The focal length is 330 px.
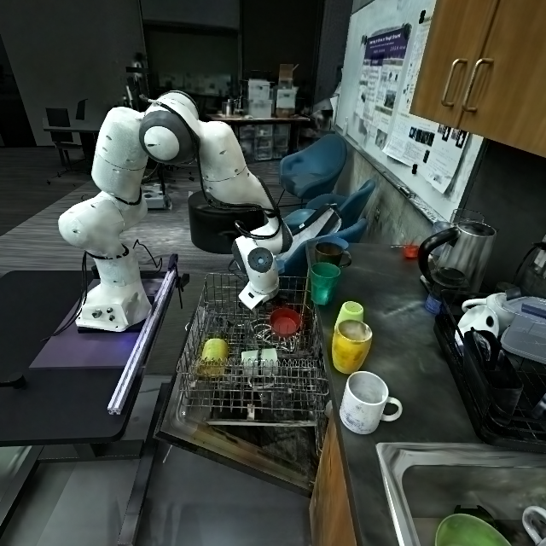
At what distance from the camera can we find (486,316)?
0.796m

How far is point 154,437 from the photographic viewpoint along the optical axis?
96.6cm

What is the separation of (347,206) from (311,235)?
40.6 cm

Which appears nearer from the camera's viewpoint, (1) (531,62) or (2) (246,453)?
(1) (531,62)

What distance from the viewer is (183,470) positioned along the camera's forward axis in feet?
4.583

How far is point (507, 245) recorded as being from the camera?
1056mm

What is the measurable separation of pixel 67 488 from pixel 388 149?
271.3 cm

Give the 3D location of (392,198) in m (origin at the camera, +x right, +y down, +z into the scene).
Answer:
(0.898, -0.563, 2.452)

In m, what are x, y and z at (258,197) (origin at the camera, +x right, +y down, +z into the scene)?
(-0.036, -0.194, 0.837)

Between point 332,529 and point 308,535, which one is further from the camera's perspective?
point 308,535

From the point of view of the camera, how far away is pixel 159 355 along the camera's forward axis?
1.936m

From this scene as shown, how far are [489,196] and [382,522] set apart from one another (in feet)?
3.570

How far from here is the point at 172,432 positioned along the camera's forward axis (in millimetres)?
970

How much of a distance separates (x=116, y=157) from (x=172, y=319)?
64.37 inches

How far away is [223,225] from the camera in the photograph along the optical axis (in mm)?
2851

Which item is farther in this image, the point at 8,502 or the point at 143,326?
the point at 8,502

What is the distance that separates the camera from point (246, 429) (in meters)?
1.157
